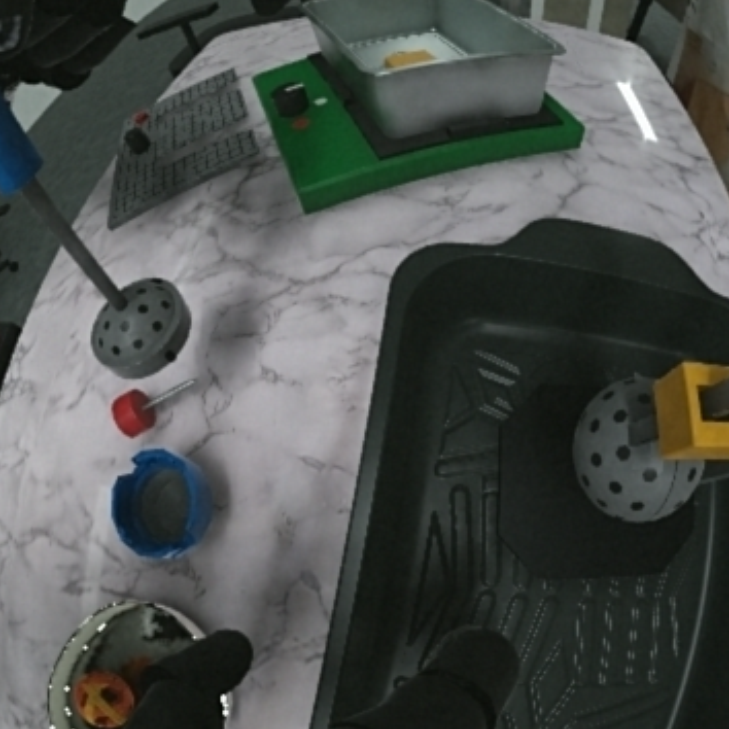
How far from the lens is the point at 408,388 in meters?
0.214

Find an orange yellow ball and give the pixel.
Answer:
(95,695)

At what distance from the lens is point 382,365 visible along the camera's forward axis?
0.190m

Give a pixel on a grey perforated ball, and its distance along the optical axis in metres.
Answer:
(641, 427), 0.100 metres

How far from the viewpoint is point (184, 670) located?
0.085 meters

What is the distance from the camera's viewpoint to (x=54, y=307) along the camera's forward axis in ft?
1.073

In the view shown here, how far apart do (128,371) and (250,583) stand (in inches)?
5.55

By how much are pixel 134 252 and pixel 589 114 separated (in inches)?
18.57

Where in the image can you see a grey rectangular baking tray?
(487, 83)

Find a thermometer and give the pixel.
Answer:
(130, 408)

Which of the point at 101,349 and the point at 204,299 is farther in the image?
the point at 204,299

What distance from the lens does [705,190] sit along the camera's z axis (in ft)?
0.925

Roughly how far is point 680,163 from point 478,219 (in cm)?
25.6

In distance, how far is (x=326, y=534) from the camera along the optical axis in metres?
0.217

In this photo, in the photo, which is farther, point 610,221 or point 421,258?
point 610,221

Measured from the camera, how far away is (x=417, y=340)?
0.227 metres

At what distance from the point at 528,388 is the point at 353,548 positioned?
5.59 inches

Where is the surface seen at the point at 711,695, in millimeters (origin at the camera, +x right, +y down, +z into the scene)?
(213, 182, 121)

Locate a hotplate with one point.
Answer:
(322, 143)

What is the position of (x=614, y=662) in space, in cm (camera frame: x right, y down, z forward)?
(15.0, 16.4, 16.1)

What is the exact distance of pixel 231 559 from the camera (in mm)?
218

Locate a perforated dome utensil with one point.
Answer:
(147, 314)

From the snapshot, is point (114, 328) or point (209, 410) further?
point (209, 410)
